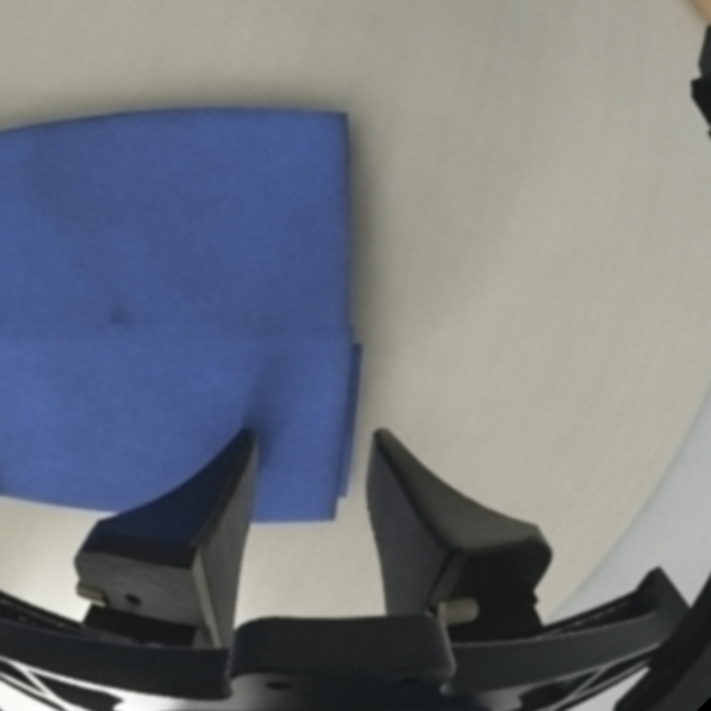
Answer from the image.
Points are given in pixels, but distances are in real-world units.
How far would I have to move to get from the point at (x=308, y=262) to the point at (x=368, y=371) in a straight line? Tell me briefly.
Just about 5.4 centimeters.
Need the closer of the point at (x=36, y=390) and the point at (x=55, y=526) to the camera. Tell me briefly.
That would be the point at (x=36, y=390).
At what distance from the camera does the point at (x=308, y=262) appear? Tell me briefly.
Depth: 10.9 centimeters.
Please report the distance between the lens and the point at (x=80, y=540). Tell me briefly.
Close to 15.4 centimeters.
